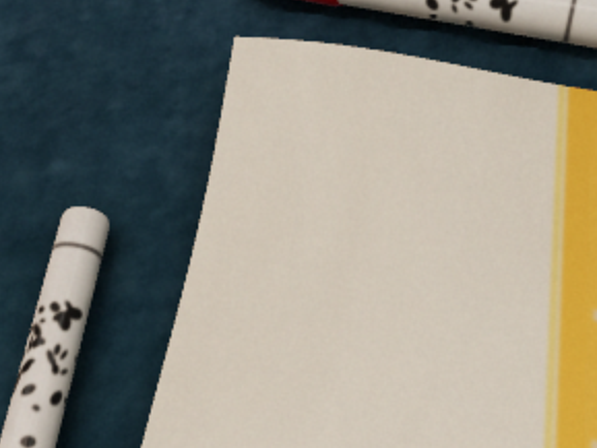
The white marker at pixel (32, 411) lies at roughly 0.29 m from the camera.
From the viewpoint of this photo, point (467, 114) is 0.31 m away.
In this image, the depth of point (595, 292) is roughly 0.29 m.
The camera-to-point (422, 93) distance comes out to 0.31 m.
